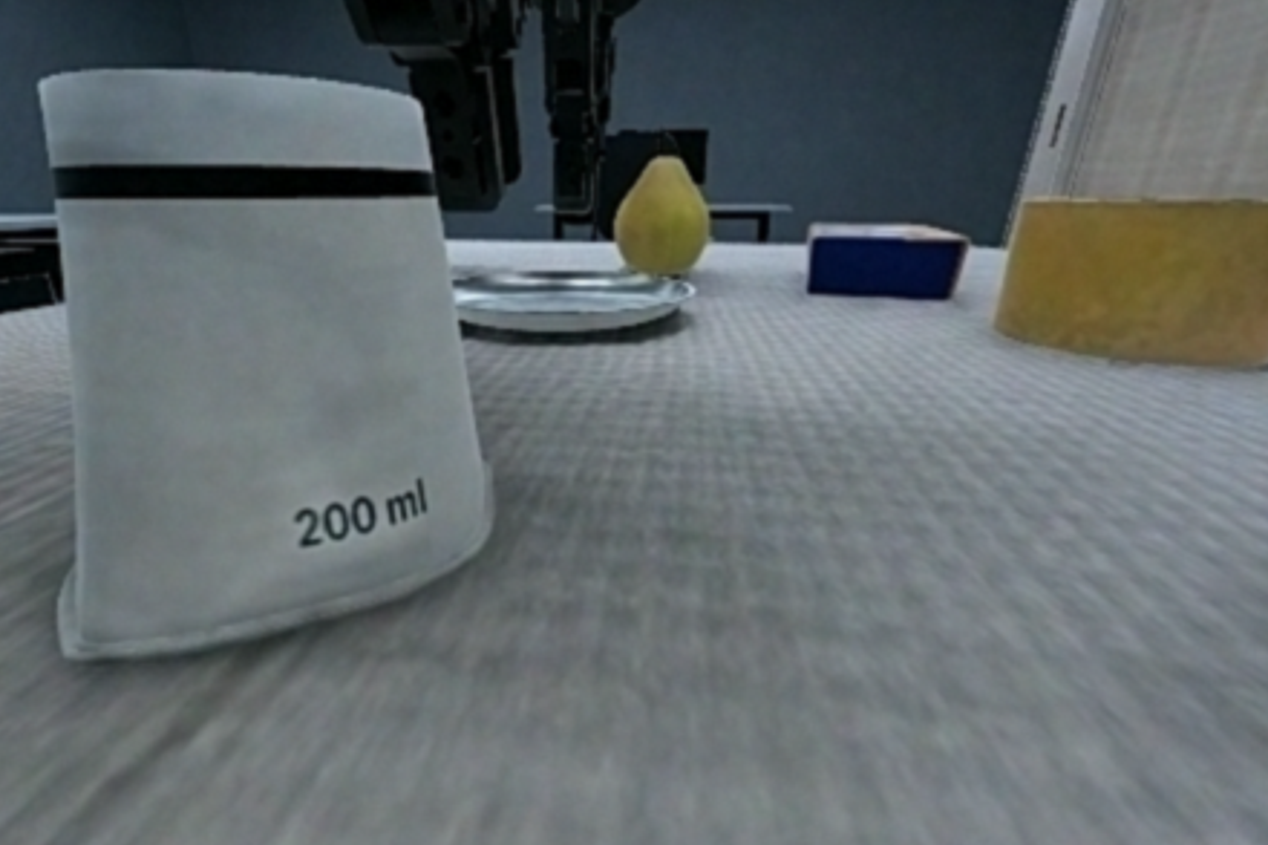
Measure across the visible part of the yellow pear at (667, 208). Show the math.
Physical size ≈ 6.5 cm
Endpoints: (629, 190), (708, 229)
Size in pixels = sqrt((708 - 629)^2 + (229 - 190)^2) = 88 px
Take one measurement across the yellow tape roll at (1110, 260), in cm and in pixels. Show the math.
Physical size ≈ 5.8 cm
Endpoints: (1165, 199), (1165, 362)
Size in pixels = 362 - 199 = 163 px
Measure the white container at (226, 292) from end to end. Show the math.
Physical size ≈ 7.3 cm
Endpoints: (259, 75), (279, 634)
Size in pixels = sqrt((279 - 259)^2 + (634 - 75)^2) = 559 px
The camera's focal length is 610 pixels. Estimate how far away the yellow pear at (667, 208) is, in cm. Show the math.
Distance = focal length * physical size / size in pixels = 610 * 6.5 / 88 = 45.1 cm
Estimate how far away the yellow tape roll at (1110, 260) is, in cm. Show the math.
Distance = focal length * physical size / size in pixels = 610 * 5.8 / 163 = 21.7 cm
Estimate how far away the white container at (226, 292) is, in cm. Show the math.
Distance = focal length * physical size / size in pixels = 610 * 7.3 / 559 = 8.0 cm
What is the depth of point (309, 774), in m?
0.07
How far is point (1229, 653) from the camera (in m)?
0.08
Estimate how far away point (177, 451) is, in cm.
8.0
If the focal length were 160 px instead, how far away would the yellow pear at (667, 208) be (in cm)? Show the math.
Distance = focal length * physical size / size in pixels = 160 * 6.5 / 88 = 11.8 cm
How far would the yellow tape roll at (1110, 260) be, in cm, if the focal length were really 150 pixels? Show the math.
Distance = focal length * physical size / size in pixels = 150 * 5.8 / 163 = 5.3 cm
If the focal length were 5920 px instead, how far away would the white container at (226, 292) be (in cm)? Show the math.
Distance = focal length * physical size / size in pixels = 5920 * 7.3 / 559 = 77.3 cm
